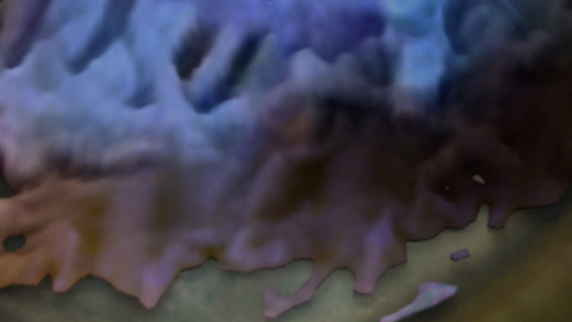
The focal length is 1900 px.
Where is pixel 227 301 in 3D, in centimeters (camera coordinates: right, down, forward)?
(-1.4, 3.4, 46.3)

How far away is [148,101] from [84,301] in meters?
0.051

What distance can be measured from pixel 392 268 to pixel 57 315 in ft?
0.271

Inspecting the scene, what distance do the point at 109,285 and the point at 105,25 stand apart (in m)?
0.064

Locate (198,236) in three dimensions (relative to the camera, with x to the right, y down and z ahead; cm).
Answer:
(-2.1, 1.9, 46.4)

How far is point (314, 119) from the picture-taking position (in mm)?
463

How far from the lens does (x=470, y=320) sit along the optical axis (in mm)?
446

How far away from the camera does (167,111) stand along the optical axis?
18.03 inches

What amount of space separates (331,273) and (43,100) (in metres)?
0.082

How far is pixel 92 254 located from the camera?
465 millimetres

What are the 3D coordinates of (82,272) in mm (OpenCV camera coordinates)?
(-50, 27, 465)

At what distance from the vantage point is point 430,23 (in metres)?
0.470

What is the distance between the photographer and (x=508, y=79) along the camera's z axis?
0.471 meters

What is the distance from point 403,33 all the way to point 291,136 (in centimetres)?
3.8

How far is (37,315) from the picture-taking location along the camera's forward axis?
46.2 centimetres

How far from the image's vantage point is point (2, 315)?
0.461 metres

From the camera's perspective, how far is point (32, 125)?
465 mm

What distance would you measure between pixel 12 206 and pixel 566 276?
136mm
